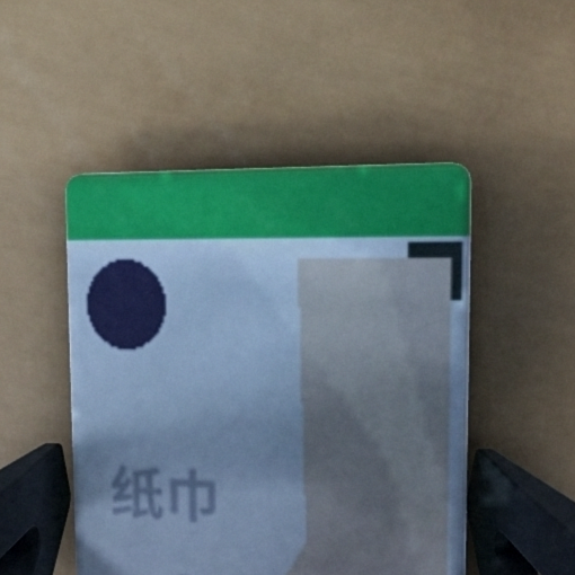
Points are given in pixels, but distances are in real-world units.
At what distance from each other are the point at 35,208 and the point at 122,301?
1.61 inches

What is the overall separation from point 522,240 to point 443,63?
38 mm

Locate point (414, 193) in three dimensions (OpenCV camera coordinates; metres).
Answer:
(0.019, -0.014, 0.092)

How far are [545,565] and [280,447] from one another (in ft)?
0.135

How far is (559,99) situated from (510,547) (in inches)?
3.31

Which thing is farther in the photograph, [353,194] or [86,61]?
[86,61]

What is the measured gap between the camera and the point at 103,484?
0.102 meters

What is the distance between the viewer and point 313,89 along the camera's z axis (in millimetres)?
124

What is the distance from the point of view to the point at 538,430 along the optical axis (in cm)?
12.2

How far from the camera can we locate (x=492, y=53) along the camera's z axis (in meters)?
0.122

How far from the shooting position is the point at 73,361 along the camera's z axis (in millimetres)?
102

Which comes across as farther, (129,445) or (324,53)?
(324,53)

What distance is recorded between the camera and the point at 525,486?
9.2 cm

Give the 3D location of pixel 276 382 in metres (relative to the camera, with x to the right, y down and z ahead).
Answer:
(-0.002, 0.015, 0.097)

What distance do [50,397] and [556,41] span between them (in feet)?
0.408

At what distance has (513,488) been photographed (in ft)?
0.307

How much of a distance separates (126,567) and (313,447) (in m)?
0.039

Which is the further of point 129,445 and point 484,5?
point 484,5

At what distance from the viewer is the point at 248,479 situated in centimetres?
9.8

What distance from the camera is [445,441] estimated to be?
0.305 ft

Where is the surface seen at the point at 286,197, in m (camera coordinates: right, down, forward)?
(0.000, -0.014, 0.095)
